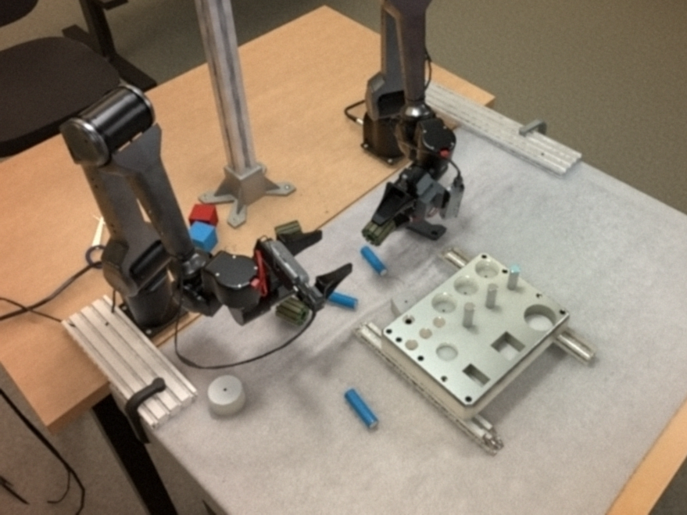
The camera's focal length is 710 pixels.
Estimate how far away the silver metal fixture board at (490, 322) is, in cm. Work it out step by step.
True size ≈ 25.2 cm
Edge pixels: (425, 396), (527, 282)
Apparent size = sqrt((527 - 425)^2 + (396 - 282)^2) = 153 px
Distance = focal length * true size / apparent size = 710 * 25.2 / 153 = 116.9 cm
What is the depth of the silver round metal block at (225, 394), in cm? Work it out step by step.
True size ≈ 5.7 cm
Edge pixels: (220, 376), (232, 413)
Apparent size = sqrt((232 - 220)^2 + (413 - 376)^2) = 39 px
Distance = focal length * true size / apparent size = 710 * 5.7 / 39 = 103.8 cm
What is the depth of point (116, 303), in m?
1.201
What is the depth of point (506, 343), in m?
1.103
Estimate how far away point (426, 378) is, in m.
1.041
